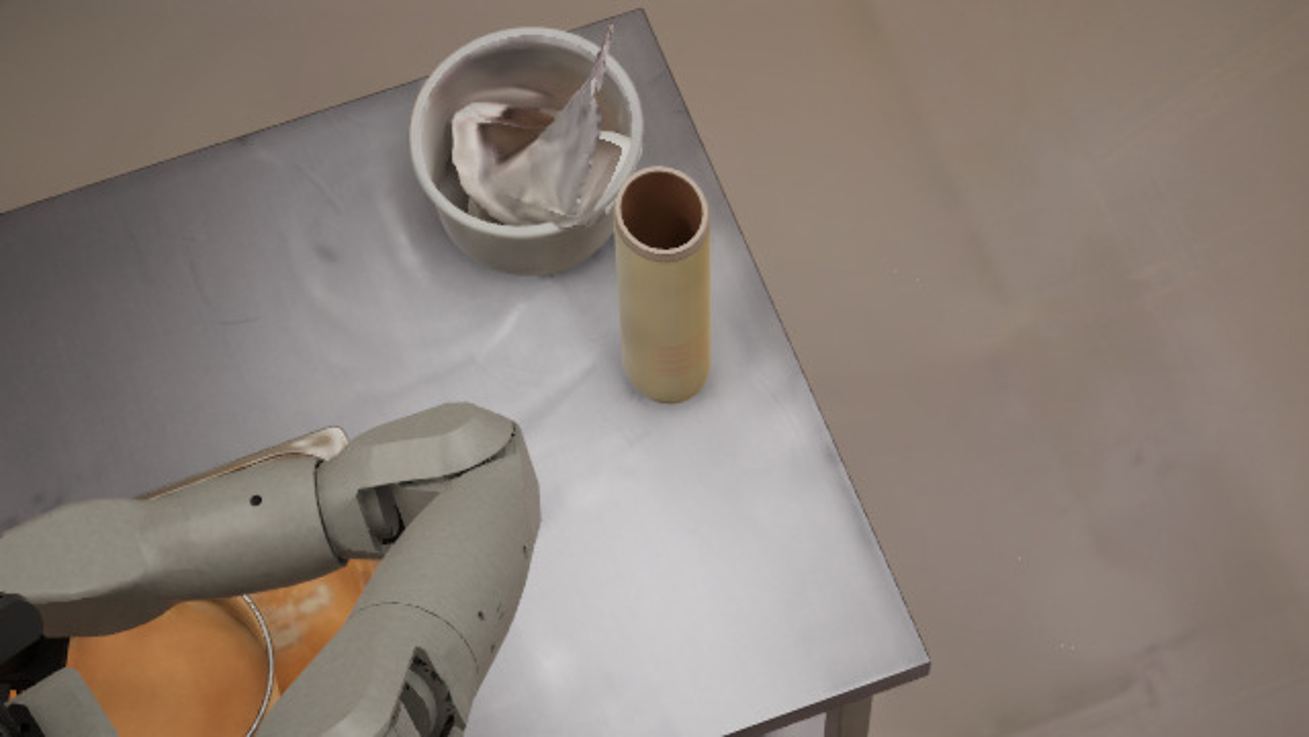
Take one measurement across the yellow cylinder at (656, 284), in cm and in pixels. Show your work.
Physical span ≈ 8.8 cm
Edges: (618, 285), (711, 283)
Apparent span = √((711 - 618)² + (285 - 283)²) = 93 px
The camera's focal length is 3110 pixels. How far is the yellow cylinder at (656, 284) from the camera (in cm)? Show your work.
Depth = focal length · physical span / apparent span = 3110 · 8.8 / 93 = 294.3 cm
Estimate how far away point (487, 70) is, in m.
3.17
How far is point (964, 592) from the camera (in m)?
3.89
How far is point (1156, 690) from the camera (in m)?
3.83
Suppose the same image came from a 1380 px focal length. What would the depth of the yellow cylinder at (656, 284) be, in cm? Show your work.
Depth = focal length · physical span / apparent span = 1380 · 8.8 / 93 = 130.6 cm
